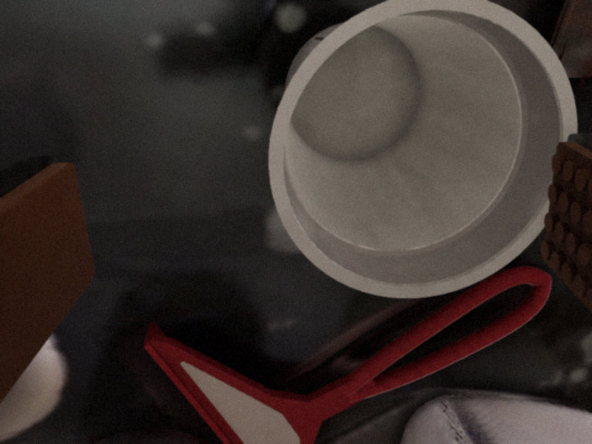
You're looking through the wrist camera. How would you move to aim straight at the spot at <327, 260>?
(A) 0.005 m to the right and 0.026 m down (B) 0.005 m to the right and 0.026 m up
A
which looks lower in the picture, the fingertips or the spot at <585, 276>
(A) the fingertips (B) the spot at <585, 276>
B
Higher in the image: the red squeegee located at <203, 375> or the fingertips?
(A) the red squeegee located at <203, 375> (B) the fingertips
B
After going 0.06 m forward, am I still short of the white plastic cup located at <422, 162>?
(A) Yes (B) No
A
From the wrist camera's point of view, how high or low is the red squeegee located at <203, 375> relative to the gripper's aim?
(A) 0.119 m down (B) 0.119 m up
A
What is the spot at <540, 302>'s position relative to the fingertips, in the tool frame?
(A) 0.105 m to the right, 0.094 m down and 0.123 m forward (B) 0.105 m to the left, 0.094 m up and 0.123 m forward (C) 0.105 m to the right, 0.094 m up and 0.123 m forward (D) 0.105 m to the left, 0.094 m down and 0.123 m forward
A
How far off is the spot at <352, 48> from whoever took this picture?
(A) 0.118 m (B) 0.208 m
B
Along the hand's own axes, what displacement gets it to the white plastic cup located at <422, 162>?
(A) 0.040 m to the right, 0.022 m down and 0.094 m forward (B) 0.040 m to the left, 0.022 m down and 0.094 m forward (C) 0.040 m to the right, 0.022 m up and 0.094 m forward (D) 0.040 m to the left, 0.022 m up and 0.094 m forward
A
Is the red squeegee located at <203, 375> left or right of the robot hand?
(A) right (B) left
B
